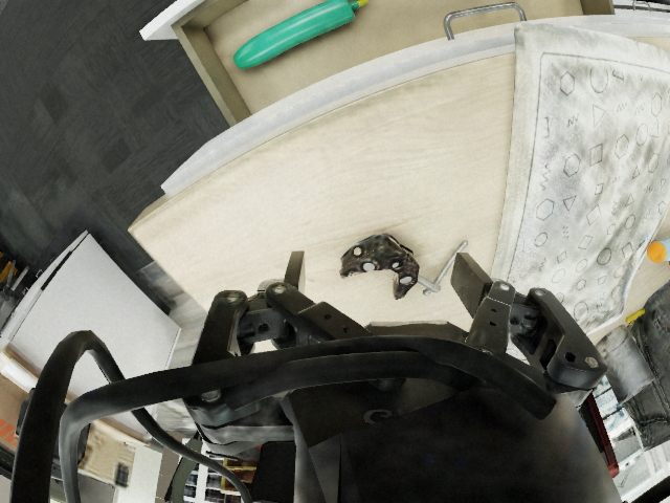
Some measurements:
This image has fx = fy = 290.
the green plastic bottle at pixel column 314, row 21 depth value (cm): 33
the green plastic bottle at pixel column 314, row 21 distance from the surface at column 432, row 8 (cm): 19
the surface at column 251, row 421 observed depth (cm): 7
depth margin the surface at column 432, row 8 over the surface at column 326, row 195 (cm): 11
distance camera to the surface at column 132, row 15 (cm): 63
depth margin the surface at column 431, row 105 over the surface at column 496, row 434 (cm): 14
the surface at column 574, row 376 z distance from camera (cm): 7
